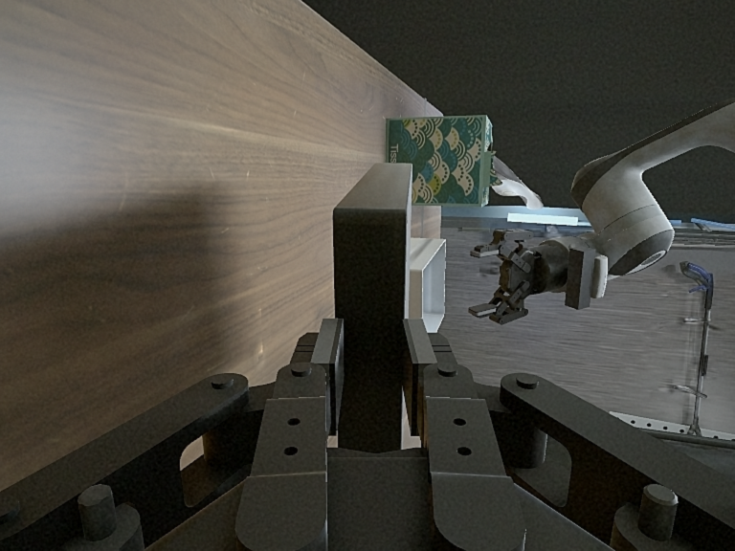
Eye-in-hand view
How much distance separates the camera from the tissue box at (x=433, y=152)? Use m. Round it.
Looks like 0.62 metres.

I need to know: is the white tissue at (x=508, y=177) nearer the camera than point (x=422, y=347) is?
No

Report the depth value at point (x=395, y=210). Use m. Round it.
That's 0.15 metres.

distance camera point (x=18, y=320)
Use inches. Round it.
About 7 inches from the camera.

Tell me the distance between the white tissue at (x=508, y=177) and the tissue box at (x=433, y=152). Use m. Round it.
About 0.13 metres apart.

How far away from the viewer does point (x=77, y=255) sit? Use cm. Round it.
About 21 centimetres from the camera.

